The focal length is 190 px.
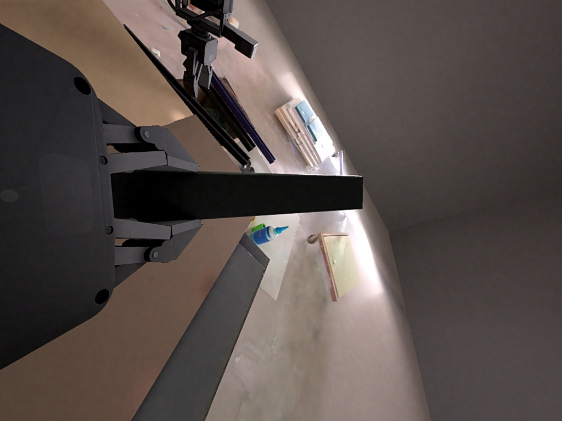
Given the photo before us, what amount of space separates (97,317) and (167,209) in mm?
239

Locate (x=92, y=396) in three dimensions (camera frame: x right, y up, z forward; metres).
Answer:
(-0.224, -0.221, 0.229)

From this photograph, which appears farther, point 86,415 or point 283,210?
point 86,415

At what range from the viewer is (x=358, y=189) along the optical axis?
219mm

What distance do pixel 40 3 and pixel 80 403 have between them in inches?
23.82

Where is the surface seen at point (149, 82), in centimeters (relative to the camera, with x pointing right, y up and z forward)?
(-29.9, 29.0, 43.7)

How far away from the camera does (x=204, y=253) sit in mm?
403

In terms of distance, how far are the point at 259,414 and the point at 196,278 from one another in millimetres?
1642

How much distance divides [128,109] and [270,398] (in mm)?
1974

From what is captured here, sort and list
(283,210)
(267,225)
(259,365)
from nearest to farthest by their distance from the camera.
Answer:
(283,210) → (267,225) → (259,365)

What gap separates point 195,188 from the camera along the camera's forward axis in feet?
0.49

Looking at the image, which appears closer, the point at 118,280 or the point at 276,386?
the point at 118,280

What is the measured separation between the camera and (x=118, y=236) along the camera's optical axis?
0.280 ft

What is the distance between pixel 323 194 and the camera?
199 mm

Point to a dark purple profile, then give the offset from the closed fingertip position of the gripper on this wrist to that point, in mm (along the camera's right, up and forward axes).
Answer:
(243, 121), offset (-66, 334, 594)

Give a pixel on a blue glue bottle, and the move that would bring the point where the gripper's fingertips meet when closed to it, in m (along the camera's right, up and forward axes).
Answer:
(267, 236), offset (0.023, -0.114, 0.597)

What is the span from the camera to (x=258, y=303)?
5.535 ft

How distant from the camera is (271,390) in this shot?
1.50 m

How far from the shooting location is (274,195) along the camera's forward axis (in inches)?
6.98
